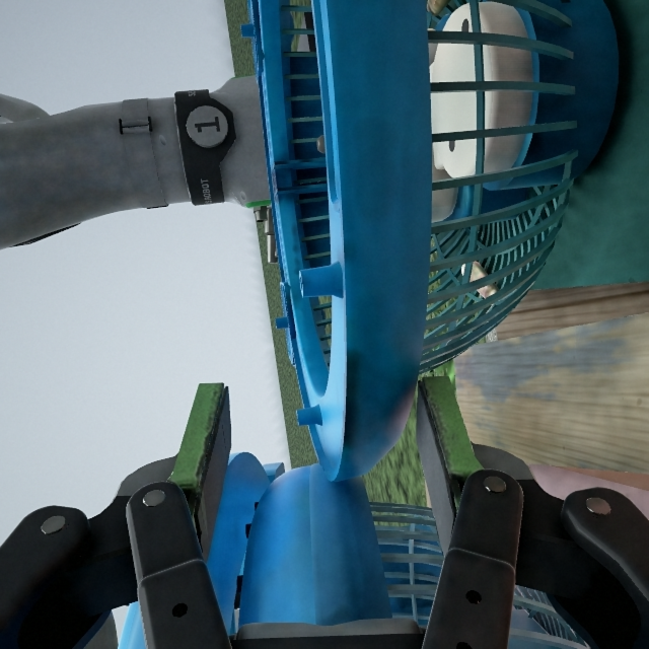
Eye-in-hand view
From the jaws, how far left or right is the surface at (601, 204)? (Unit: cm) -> 10.0 cm right
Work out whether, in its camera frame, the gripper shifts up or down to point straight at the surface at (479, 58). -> Up
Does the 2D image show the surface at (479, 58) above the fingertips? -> Yes
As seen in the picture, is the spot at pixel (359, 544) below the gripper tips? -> Yes
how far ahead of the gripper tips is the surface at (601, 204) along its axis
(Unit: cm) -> 6.3 cm
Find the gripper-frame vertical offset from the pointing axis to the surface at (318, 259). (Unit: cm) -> 4.3 cm down
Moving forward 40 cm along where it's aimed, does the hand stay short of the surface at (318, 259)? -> No
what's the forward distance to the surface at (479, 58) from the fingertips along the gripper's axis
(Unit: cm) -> 3.8 cm
